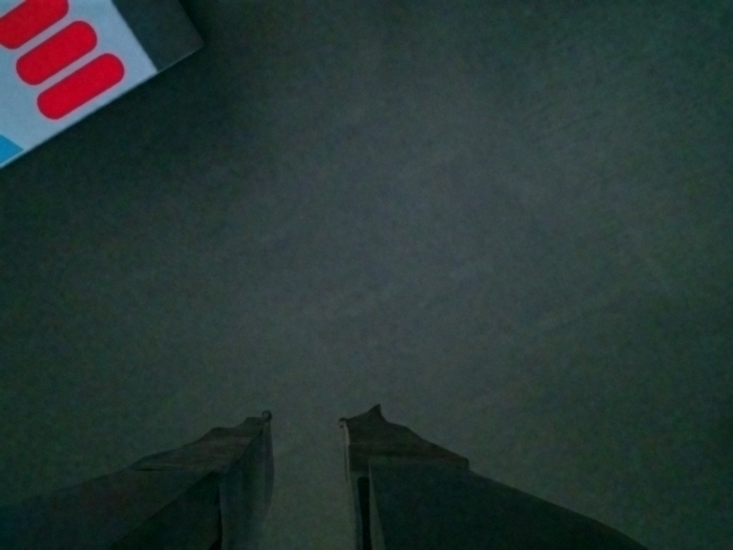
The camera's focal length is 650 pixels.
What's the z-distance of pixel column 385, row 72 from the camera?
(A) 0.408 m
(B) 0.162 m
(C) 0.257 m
(B) 0.162 m
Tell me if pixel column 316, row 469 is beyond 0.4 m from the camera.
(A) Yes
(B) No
(B) No
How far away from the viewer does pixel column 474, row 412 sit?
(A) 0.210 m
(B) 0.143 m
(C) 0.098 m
(A) 0.210 m
